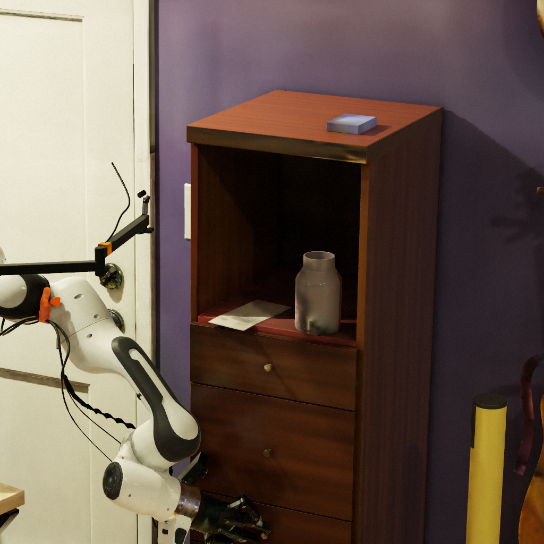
(1) Estimate depth: the box seen at column 362, row 122. Answer in a sentence.
Solution: In this image, the depth of the box seen at column 362, row 122 is roughly 331 centimetres.
(2) Estimate the camera's range to the jar seen at column 321, row 299. Answer in a sentence.
Solution: Measured from the camera, the jar seen at column 321, row 299 is 335 centimetres away.
(3) Can you tell if the spot at pixel column 76, row 517 is closer to the camera than the envelope seen at column 257, row 309?
Solution: No
(4) From this vantage point, how far off is the barrier post seen at column 493, row 417? Answer in a sentence.
Solution: In this image, the depth of the barrier post seen at column 493, row 417 is roughly 334 centimetres.
(5) Estimate how far from the lens the spot at pixel column 426, row 329 is. Answer in a sentence.
Solution: The distance between the lens and the spot at pixel column 426, row 329 is 365 centimetres.
(6) In this picture, how far from the camera is the spot at pixel column 120, row 321? Answer in a sentence.
Solution: The spot at pixel column 120, row 321 appears at a camera distance of 403 centimetres.
(7) Estimate the distance from the camera to the spot at pixel column 170, row 33. Answer in a sentence.
Solution: Along the camera's viewing axis, the spot at pixel column 170, row 33 is 380 centimetres out.
